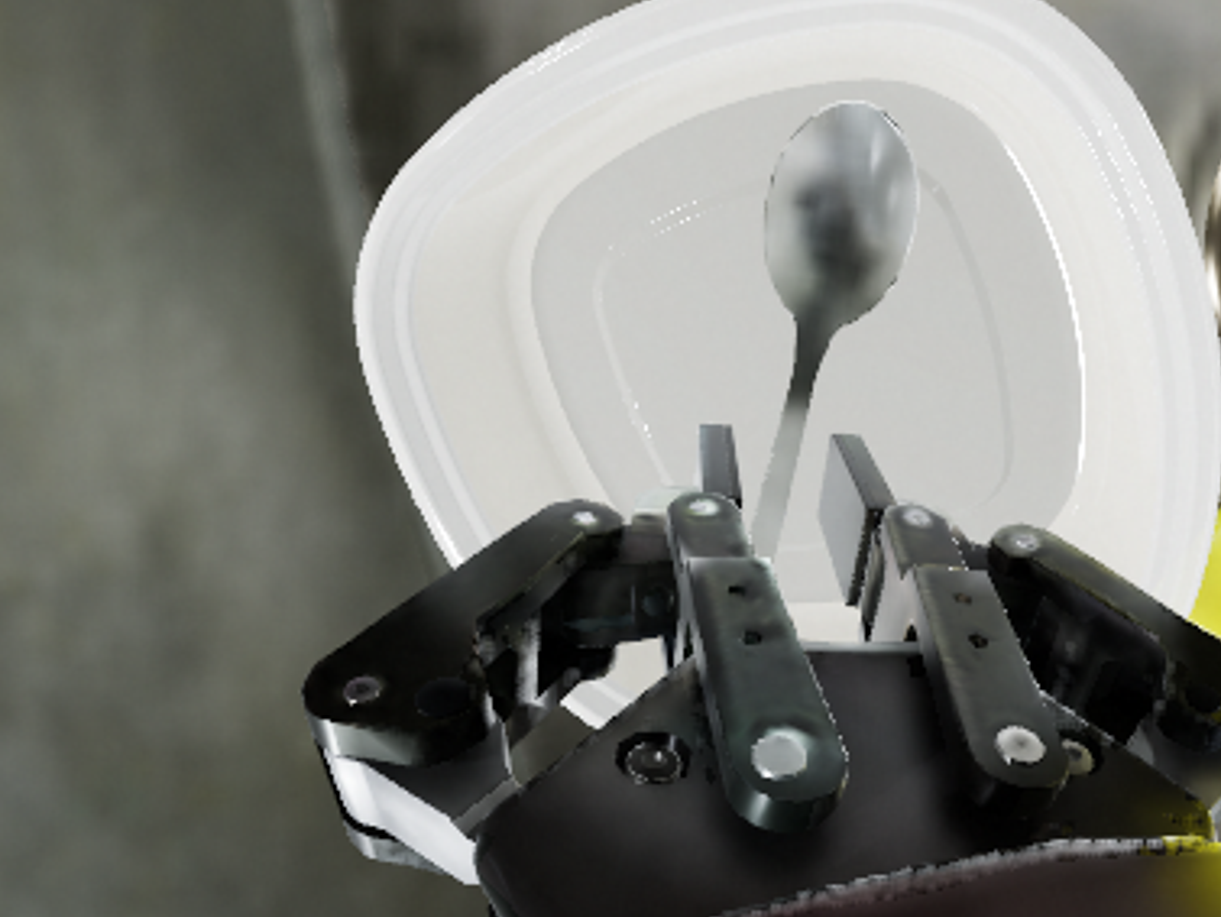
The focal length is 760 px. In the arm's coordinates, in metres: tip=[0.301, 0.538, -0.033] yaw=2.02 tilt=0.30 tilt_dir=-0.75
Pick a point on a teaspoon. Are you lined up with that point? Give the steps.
Teaspoon: at (837, 196)
Where the gripper would land: (781, 452)
Error right in the image ≈ 0.004 m
Error up in the image ≈ 0.060 m
Image right, in the arm's axes = (cos(yaw), sin(yaw)) = (cos(2.02), sin(2.02)) = (-0.434, 0.901)
Image up, in the arm's axes = (-sin(yaw), cos(yaw)) = (-0.901, -0.434)
Move = error right · image right + error up · image up = 0.004 · (-0.434, 0.901) + 0.060 · (-0.901, -0.434) = (-0.056, -0.022) m
New position = tip + move = (0.301, 0.538) + (-0.056, -0.022) = (0.245, 0.516) m
Length of the move = √((-0.056)² + (-0.022)²) = 0.060 m
Lined up (within 0.02 m)? 0.060 ≥ 0.02, so no
